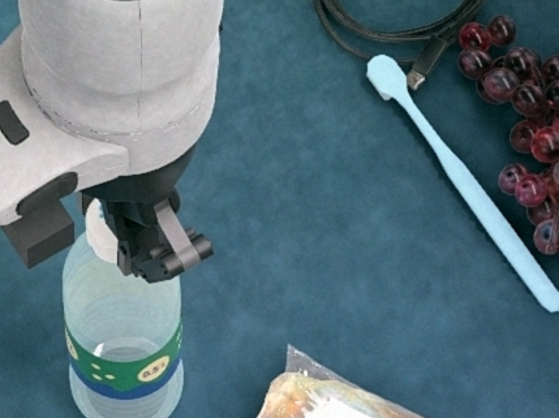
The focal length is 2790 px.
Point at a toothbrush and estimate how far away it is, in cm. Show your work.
Pixel: (396, 87)
Edge pixels: (372, 57), (554, 311)
Span in pixels = sqrt((554 - 372)^2 + (311 - 57)^2) = 312 px
Physical span ≈ 19.0 cm
Depth = focal length * physical span / span in pixels = 2790 * 19.0 / 312 = 169.9 cm
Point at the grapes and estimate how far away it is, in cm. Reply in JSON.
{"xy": [524, 69], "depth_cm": 166.7}
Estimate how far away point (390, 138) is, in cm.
169.0
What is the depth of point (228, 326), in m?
1.645
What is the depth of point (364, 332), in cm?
164.2
